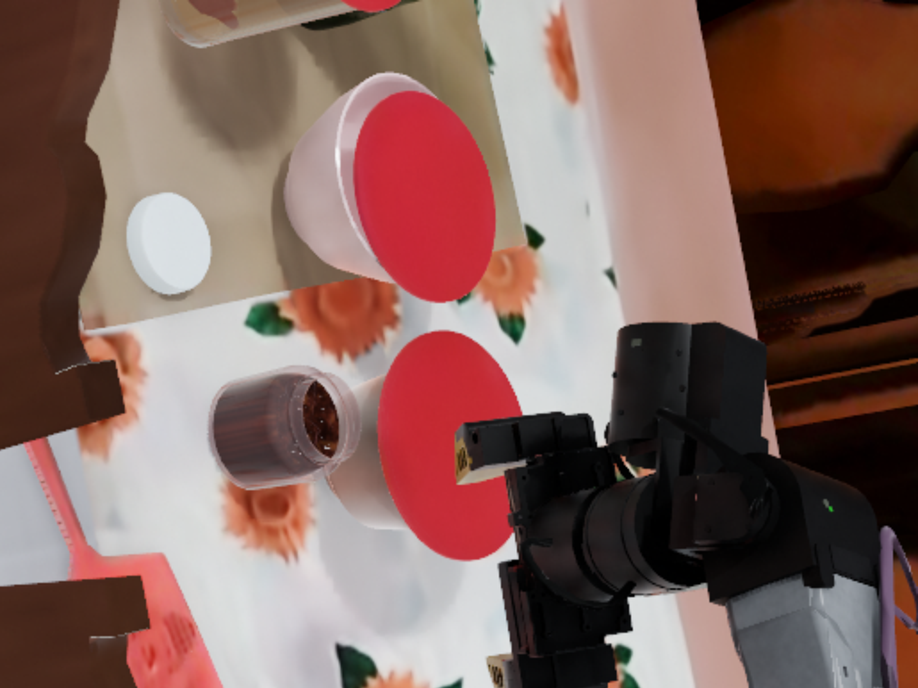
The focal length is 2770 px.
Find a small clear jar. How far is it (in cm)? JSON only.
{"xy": [262, 419], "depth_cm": 154.7}
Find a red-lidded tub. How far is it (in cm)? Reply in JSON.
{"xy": [409, 200], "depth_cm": 161.5}
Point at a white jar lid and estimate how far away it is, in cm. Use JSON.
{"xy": [182, 232], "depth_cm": 156.6}
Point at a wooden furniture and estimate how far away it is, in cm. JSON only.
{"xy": [806, 400], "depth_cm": 207.1}
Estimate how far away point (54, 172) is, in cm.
113.8
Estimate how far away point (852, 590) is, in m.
1.267
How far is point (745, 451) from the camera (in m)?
1.328
